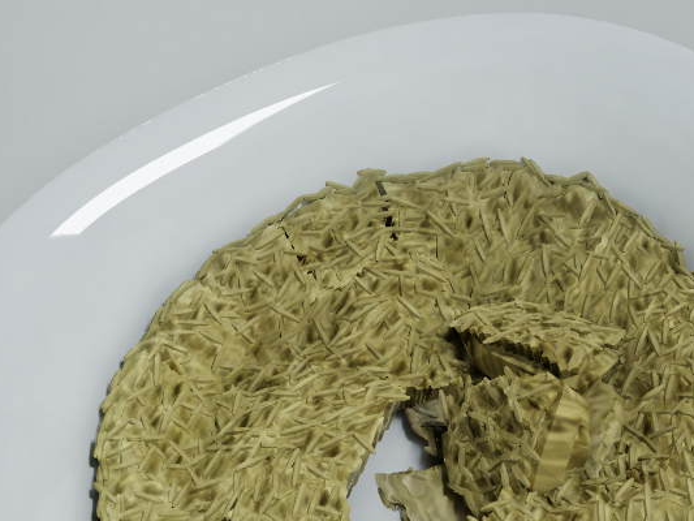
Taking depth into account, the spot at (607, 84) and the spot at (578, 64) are 0.008 metres apart.
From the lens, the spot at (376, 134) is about 0.445 metres away.
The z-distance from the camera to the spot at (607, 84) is 0.441 metres.
